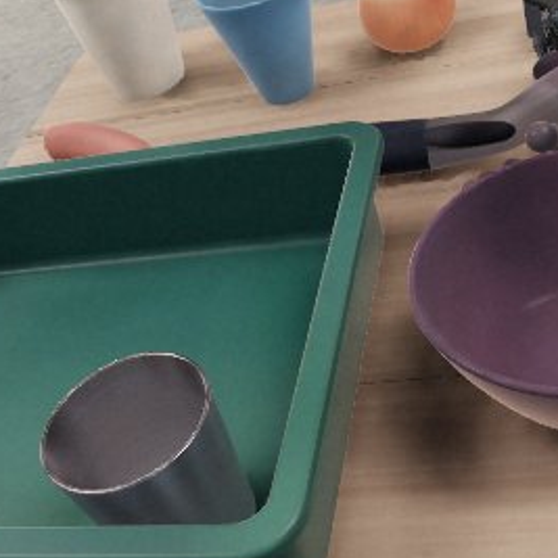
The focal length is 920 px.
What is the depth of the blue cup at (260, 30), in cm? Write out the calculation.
True size ≈ 6.7 cm
Edges: (217, 33), (311, 28)
Size in pixels = sqrt((311 - 217)^2 + (33 - 28)^2) = 94 px
Distance from the camera = focal length * true size / size in pixels = 920 * 6.7 / 94 = 65.6 cm
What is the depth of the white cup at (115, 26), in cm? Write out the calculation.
True size ≈ 7.4 cm
Edges: (77, 37), (169, 12)
Size in pixels = sqrt((169 - 77)^2 + (37 - 12)^2) = 95 px
Distance from the camera = focal length * true size / size in pixels = 920 * 7.4 / 95 = 71.7 cm
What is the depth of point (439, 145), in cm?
56.0
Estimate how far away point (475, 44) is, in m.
0.695
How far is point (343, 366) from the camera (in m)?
0.430
